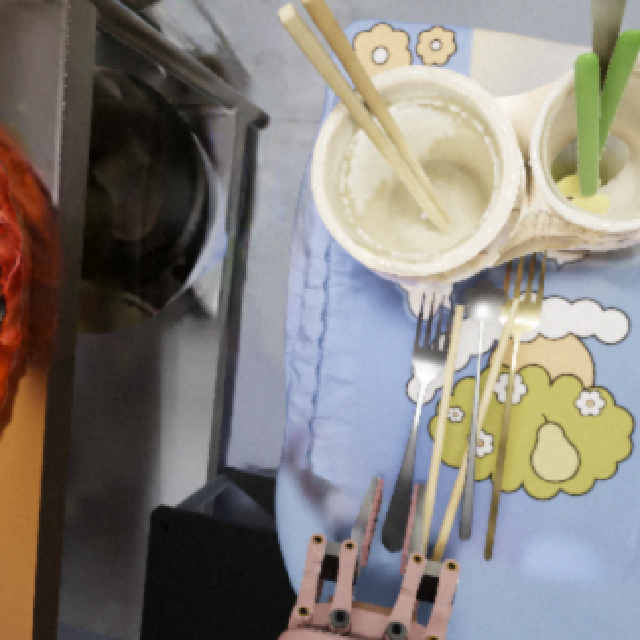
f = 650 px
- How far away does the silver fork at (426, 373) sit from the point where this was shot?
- ~440 mm
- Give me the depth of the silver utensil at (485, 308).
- ~428 mm
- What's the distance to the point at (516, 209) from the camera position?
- ~300 mm
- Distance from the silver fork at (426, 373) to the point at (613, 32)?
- ~234 mm
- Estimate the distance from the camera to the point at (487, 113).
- ~266 mm
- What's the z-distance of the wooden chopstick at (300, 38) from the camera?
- ~231 mm
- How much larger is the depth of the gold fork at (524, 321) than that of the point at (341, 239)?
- ~135 mm
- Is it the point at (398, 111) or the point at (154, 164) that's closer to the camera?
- The point at (398, 111)
